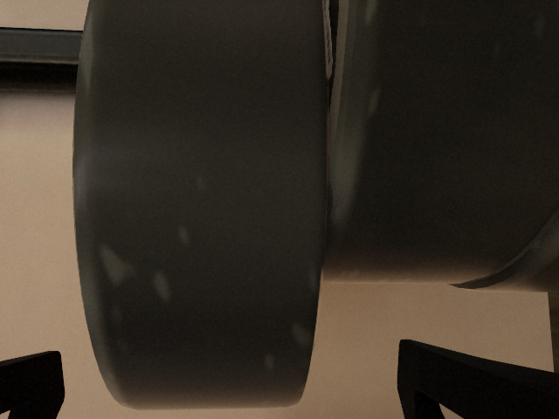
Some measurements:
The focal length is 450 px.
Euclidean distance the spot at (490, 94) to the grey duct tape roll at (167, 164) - 6.0 cm
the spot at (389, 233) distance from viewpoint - 9.8 cm
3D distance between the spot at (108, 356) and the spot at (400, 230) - 6.9 cm
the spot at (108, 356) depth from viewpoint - 9.8 cm
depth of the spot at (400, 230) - 9.7 cm
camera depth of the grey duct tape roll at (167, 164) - 8.5 cm
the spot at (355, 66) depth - 7.6 cm
